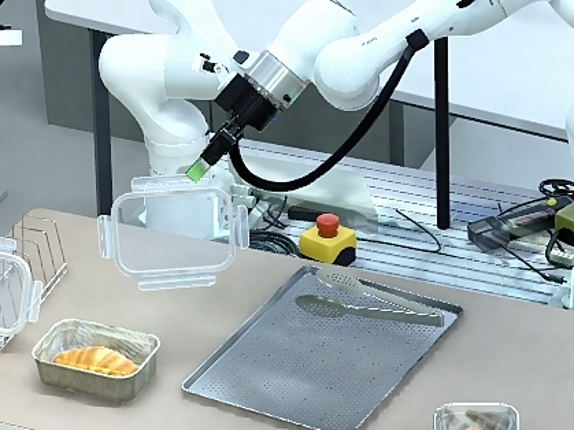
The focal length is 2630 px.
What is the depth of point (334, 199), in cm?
483.7
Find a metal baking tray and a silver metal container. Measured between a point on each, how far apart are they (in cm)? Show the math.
Metal baking tray: at (288, 295), depth ≈ 438.7 cm
Silver metal container: at (89, 382), depth ≈ 414.5 cm
Gap across the image ≈ 34.1 cm
Depth gap = 438.7 - 414.5 = 24.2 cm
Total distance = √(gap across the image² + depth gap²) = √(34.1² + 24.2²) = 41.8 cm
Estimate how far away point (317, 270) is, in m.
4.433
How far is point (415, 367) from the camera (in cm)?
420.1
